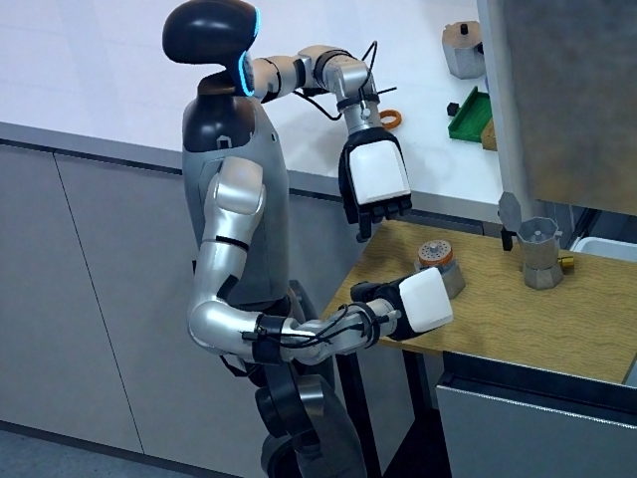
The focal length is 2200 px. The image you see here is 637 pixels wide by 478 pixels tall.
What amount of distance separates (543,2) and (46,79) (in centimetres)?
107.2

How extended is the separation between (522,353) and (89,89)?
3.294 ft

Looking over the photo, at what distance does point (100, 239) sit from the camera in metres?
3.885

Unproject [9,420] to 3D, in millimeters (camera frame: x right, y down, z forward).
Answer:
(-615, 361, 4383)

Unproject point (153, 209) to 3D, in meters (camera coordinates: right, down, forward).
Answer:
(-0.282, -0.050, 3.768)

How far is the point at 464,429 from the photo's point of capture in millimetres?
3219

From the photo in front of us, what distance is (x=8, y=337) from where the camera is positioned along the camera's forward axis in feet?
13.775

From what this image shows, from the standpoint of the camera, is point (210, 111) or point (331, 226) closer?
point (210, 111)

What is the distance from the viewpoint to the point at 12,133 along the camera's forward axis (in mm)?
3783

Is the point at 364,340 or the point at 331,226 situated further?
the point at 331,226

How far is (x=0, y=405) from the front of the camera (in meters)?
4.363

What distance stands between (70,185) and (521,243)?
0.918 m

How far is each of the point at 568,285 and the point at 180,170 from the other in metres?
0.737

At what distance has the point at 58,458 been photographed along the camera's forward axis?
435.1 centimetres

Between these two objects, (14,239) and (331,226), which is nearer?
(331,226)

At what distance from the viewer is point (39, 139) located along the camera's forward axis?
3.763m

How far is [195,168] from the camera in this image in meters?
3.130
